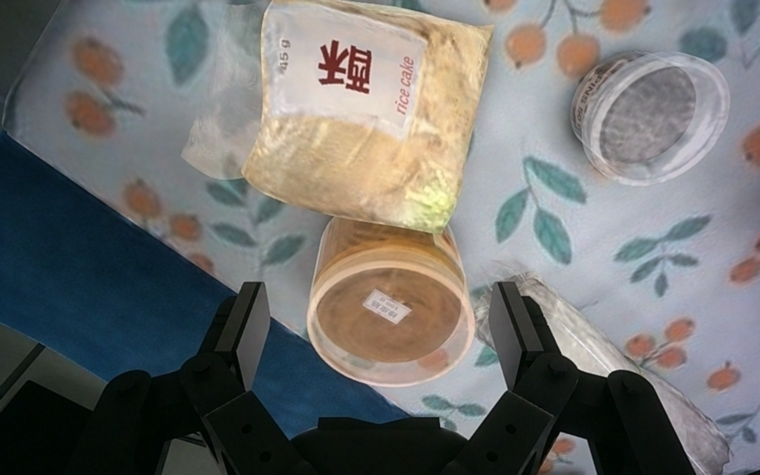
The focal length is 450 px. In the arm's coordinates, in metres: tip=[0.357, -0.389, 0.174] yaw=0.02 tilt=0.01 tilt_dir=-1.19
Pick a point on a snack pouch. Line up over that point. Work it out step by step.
Snack pouch: pixel (380, 112)
Where the gripper would land: (379, 189)
Offset right in the image ≈ 0.001 m
Offset up in the image ≈ 0.063 m
Image right, in the arm's axes = (cos(yaw), sin(yaw)) = (cos(0.02), sin(0.02)) = (1.000, 0.020)
Image up, in the arm's axes = (-sin(yaw), cos(yaw)) = (-0.020, 1.000)
Move = offset right × image right + offset up × image up = 0.001 × (1.000, 0.020) + 0.063 × (-0.020, 1.000) = (0.000, 0.063) m
Goal = tip + move = (0.357, -0.389) + (0.000, 0.063) = (0.357, -0.326) m
Distance to move = √(0.000² + 0.063²) = 0.063 m
Lined up already (within 0.02 m)? 0.063 ≥ 0.02, so no
